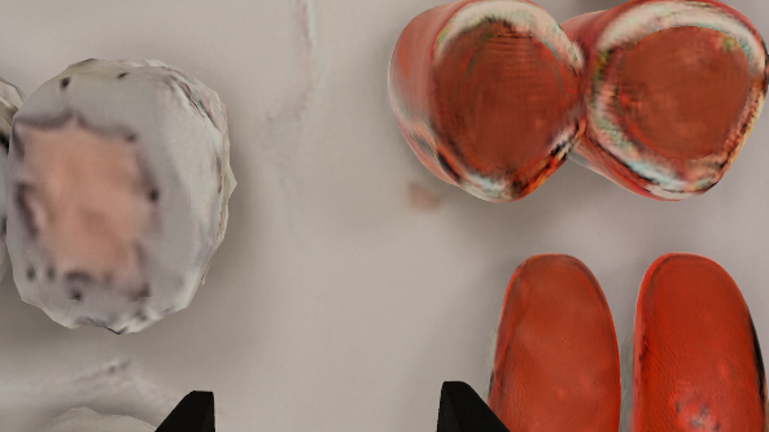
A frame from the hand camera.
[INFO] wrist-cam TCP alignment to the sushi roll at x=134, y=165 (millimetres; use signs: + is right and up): (-31, 14)
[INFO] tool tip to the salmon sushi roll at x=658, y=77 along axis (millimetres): 55
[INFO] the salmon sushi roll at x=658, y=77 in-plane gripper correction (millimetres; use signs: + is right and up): (56, 24)
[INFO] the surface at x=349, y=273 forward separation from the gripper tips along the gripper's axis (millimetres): 70
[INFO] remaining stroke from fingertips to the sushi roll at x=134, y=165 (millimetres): 43
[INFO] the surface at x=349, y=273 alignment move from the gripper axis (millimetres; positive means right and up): (4, -26)
